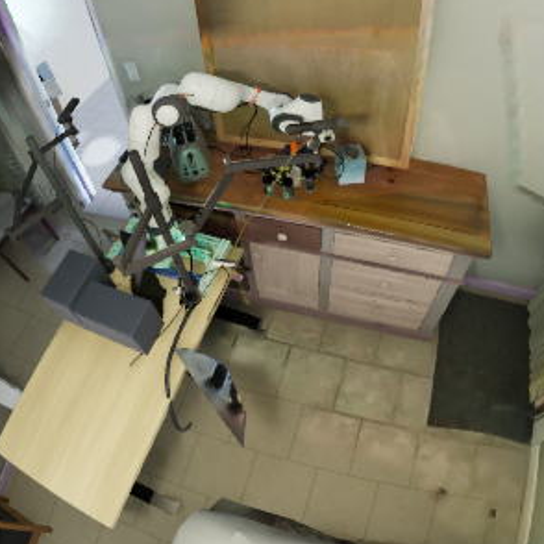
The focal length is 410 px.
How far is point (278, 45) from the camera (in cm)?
146.2
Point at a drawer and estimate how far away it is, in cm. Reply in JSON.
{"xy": [417, 287], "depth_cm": 180.6}
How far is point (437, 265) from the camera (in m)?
1.639
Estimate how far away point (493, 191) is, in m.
1.773
